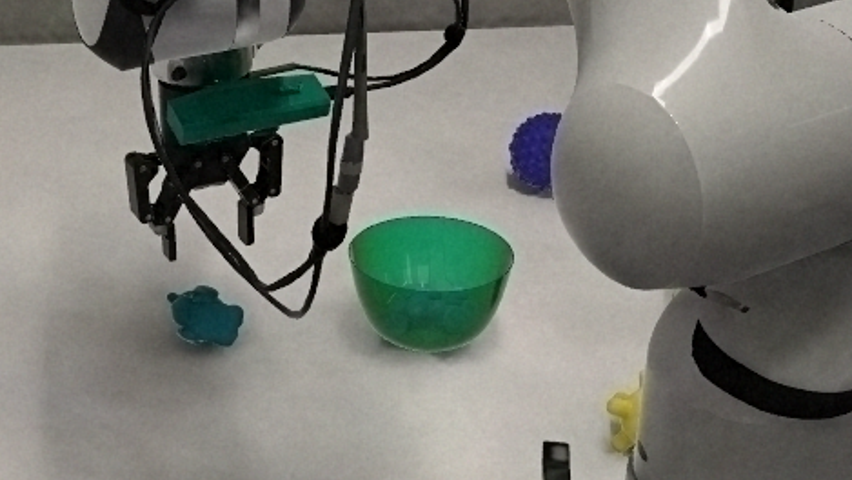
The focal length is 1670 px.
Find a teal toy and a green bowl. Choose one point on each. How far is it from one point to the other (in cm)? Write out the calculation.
Teal toy: pixel (218, 320), depth ~ 154.0 cm
Green bowl: pixel (465, 262), depth ~ 159.5 cm
Offset across the image ~ 24.3 cm
Depth offset = 159.5 - 154.0 = 5.5 cm
Straight-line distance = sqrt(offset across the image**2 + depth offset**2) = sqrt(24.3**2 + 5.5**2) = 24.9 cm
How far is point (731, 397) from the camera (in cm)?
79.2
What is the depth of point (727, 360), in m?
0.794
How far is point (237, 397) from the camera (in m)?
1.480
